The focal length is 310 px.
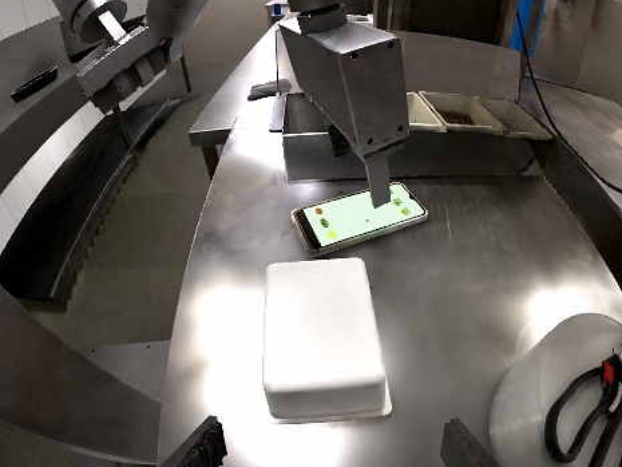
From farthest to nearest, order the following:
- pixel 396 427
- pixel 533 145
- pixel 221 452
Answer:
1. pixel 533 145
2. pixel 396 427
3. pixel 221 452

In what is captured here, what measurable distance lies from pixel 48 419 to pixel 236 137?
0.554m

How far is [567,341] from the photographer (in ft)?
0.545

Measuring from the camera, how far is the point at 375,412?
0.222 metres

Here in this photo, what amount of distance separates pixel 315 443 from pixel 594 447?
217 millimetres

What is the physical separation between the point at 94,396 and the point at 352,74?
0.547 m

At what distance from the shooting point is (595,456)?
0.319 ft

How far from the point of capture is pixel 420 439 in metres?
0.207

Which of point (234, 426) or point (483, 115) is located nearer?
point (234, 426)

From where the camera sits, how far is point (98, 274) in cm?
140.7

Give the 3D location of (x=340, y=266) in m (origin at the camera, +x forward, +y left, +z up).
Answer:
(0.252, -0.024, -0.028)

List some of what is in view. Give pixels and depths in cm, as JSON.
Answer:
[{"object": "off-white rectangular container", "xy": [499, 107], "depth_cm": 47.8}, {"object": "white rectangular container", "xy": [336, 305], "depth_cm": 22.7}]

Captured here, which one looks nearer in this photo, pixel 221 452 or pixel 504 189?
pixel 221 452

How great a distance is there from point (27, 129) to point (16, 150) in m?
0.125

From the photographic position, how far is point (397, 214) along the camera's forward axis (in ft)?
1.230

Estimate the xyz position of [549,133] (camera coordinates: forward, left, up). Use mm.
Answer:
(390, -398, 172)

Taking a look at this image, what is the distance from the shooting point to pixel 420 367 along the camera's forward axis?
25.3cm

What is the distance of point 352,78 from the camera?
0.177 m
